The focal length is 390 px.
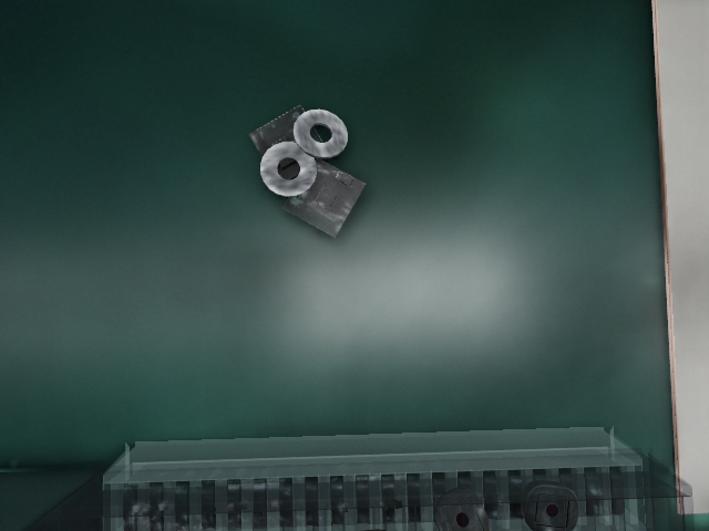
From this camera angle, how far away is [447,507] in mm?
193

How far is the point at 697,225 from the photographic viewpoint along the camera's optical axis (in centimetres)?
24.4

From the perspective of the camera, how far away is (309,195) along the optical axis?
0.238 m

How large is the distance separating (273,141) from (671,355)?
280mm

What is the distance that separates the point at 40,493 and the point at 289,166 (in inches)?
8.96

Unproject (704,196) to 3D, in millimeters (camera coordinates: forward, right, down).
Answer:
(245, 220, -44)

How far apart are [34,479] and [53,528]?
47 mm

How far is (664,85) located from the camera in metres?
0.248

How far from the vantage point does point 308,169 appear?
0.236m

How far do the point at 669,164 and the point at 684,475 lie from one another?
0.192 metres

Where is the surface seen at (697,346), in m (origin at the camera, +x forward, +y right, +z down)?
(0.240, 0.212, 0.050)

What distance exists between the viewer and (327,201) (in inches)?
9.29

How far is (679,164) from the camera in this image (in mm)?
246

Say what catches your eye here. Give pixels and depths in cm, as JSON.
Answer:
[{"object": "light grey ring", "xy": [281, 153], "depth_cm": 23.5}]

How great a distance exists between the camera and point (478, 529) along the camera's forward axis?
0.620 ft
